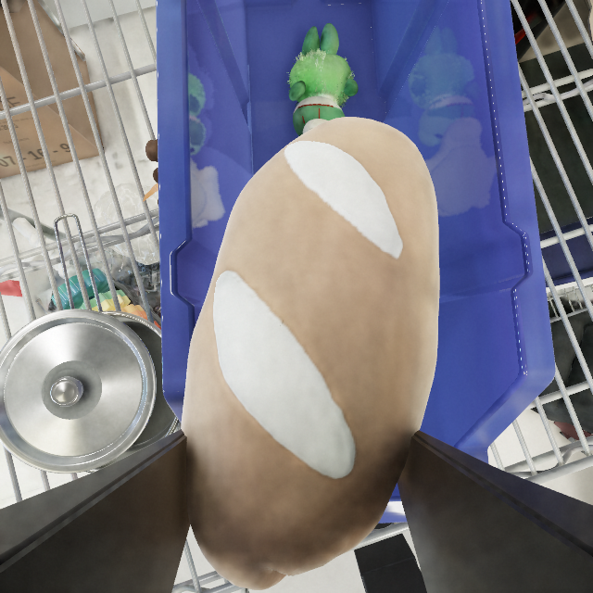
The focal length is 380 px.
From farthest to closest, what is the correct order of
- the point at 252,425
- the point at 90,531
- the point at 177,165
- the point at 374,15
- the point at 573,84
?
the point at 573,84
the point at 374,15
the point at 177,165
the point at 252,425
the point at 90,531

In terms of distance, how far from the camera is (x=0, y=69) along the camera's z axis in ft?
2.32

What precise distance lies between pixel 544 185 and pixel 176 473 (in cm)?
79.2

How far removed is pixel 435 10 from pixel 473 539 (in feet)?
0.77

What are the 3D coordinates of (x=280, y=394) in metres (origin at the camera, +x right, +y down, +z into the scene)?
(-0.003, 0.019, 0.073)

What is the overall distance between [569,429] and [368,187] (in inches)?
43.65

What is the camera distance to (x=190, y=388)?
8.8 centimetres

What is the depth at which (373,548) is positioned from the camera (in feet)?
1.90

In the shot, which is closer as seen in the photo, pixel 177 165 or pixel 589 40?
pixel 177 165

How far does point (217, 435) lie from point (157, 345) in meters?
0.20

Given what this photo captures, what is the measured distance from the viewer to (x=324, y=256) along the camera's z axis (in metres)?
0.08

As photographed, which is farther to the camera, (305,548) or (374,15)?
(374,15)

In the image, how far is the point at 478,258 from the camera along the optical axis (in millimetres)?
166

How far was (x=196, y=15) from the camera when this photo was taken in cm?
16.2

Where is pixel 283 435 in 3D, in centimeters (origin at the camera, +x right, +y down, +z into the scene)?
(-0.3, 2.7, 7.3)

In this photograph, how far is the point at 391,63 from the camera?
24.4 centimetres

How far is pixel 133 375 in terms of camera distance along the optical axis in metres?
0.24
